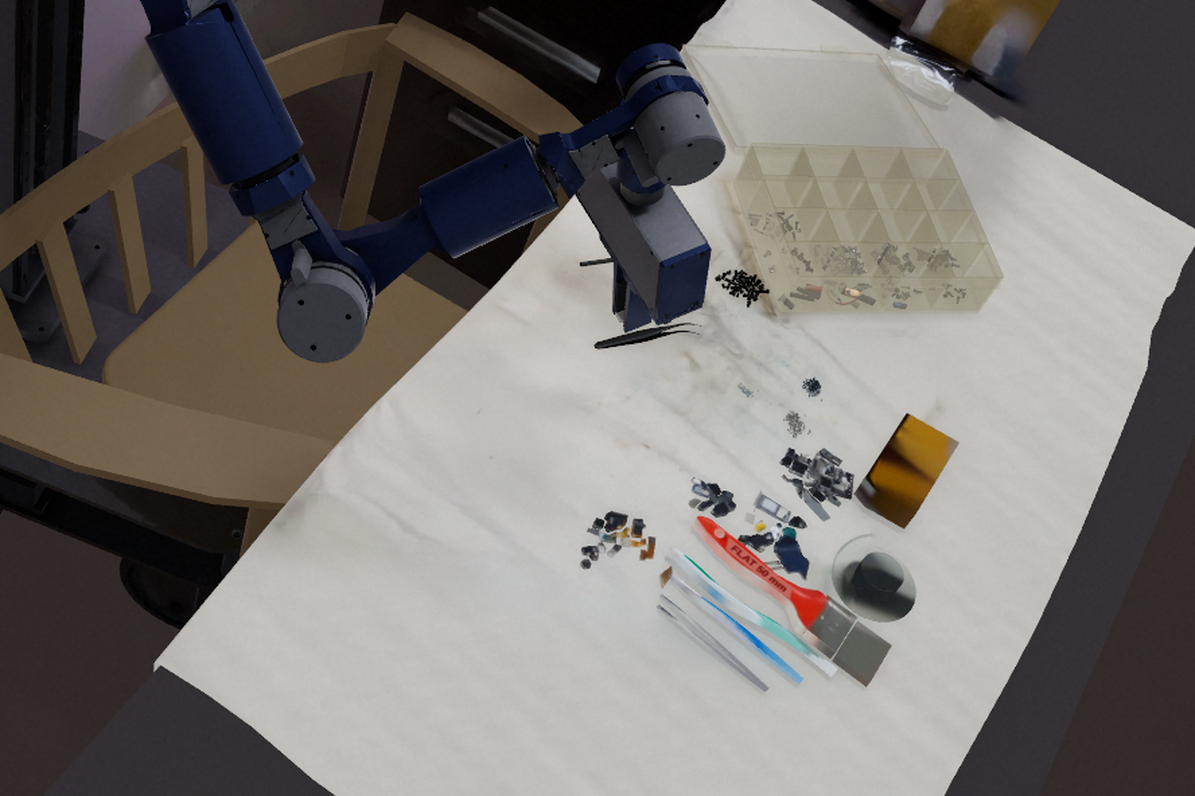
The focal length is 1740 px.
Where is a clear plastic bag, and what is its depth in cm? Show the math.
Pixel: (910, 65)
Edge pixels: (889, 52), (954, 89)
Size in the image = sqrt((954 - 889)**2 + (89 - 52)**2) = 75 px
Physical size ~ 8.6 cm
Depth = focal length * physical size / size in the image = 1740 * 8.6 / 75 = 199.5 cm
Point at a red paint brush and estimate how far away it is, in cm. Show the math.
Pixel: (822, 628)
Edge pixels: (695, 518), (878, 666)
Size in the image = sqrt((878 - 695)**2 + (666 - 518)**2) = 235 px
Physical size ~ 20.6 cm
Depth = focal length * physical size / size in the image = 1740 * 20.6 / 235 = 152.5 cm
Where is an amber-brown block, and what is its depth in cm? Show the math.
Pixel: (904, 473)
Edge pixels: (879, 454), (932, 487)
Size in the image = sqrt((932 - 879)**2 + (487 - 454)**2) = 62 px
Physical size ~ 5.8 cm
Depth = focal length * physical size / size in the image = 1740 * 5.8 / 62 = 162.8 cm
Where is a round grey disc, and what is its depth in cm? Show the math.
Pixel: (860, 568)
Edge pixels: (841, 551), (905, 615)
Size in the image = sqrt((905 - 841)**2 + (615 - 551)**2) = 91 px
Physical size ~ 8.1 cm
Depth = focal length * physical size / size in the image = 1740 * 8.1 / 91 = 154.9 cm
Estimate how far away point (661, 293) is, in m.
1.395
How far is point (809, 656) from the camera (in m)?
1.514
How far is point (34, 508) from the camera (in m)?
2.019
